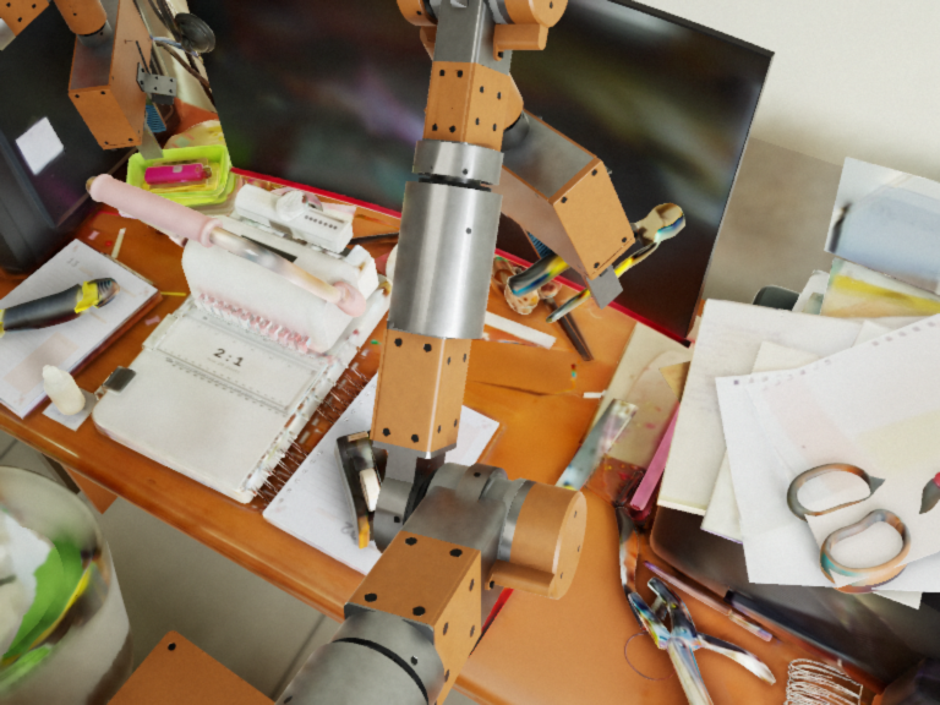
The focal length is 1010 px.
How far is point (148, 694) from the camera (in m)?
1.471
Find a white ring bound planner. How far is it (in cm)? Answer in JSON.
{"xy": [313, 484], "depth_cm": 105.1}
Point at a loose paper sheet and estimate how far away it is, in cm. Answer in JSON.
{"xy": [856, 410], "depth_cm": 80.9}
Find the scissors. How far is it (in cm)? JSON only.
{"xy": [825, 559], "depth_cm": 72.9}
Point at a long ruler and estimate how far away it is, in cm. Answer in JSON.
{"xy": [600, 446], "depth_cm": 107.3}
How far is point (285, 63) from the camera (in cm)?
107.8
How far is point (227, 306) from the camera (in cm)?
114.8
